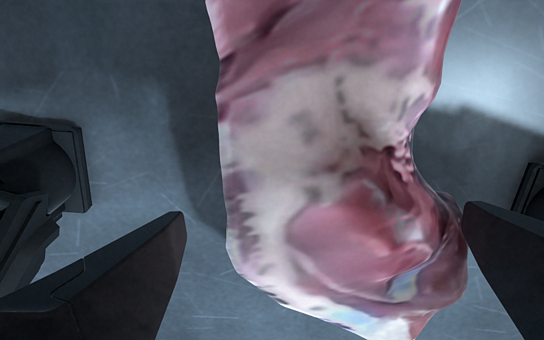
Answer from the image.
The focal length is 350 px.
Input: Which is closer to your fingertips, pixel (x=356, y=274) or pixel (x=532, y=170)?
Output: Pixel (x=356, y=274)
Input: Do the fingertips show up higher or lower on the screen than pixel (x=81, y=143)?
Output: Lower
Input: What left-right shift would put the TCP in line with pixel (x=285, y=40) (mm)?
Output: 12 mm left
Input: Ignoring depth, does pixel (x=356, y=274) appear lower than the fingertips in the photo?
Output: Yes
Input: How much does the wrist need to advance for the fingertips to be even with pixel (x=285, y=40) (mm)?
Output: 39 mm
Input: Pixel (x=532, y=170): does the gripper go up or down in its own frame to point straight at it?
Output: Down
